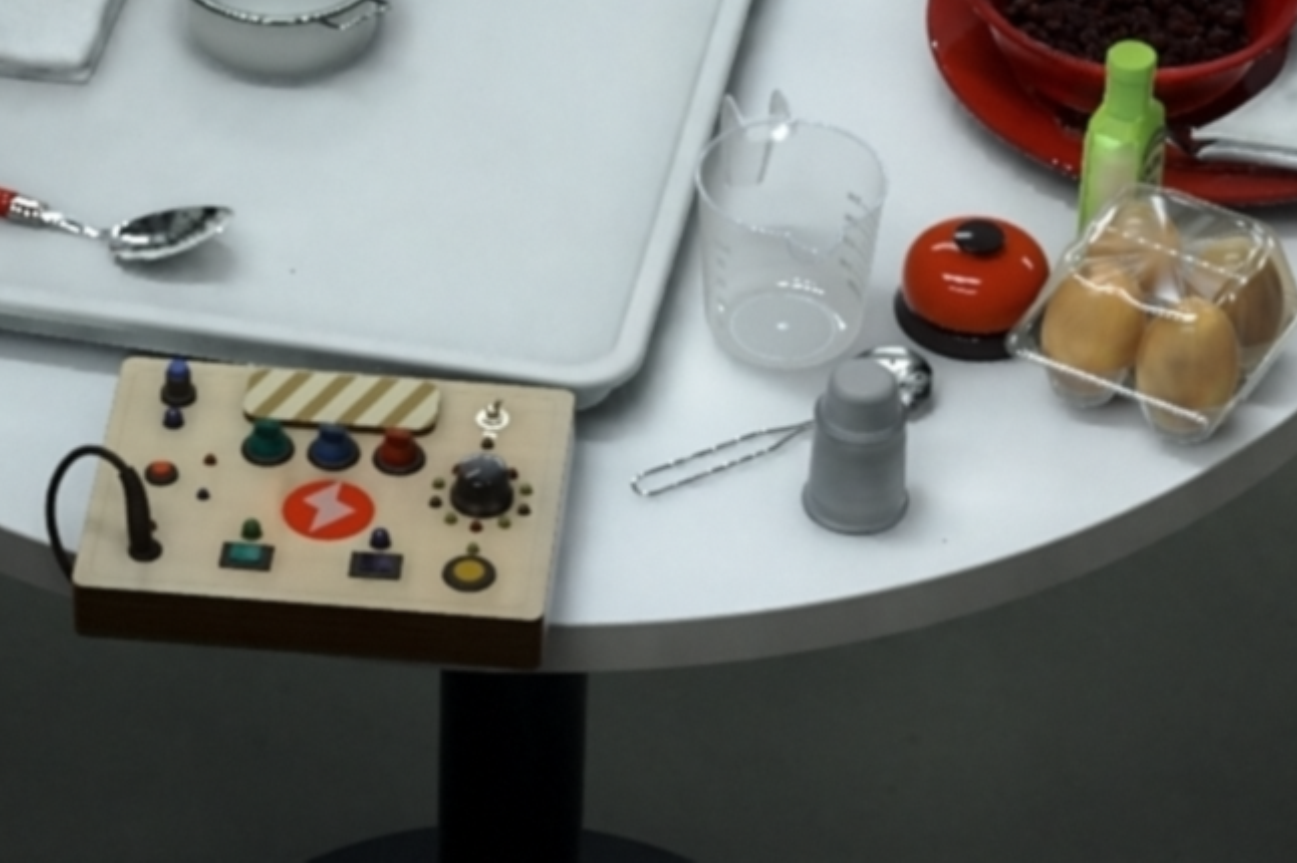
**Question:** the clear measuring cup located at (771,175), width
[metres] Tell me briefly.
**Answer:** Somewhere near 0.08 metres.

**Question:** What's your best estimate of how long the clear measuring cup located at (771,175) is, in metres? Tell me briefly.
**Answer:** Best guess, 0.11 metres.

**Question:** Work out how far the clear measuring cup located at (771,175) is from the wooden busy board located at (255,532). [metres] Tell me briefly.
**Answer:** Roughly 0.31 metres.

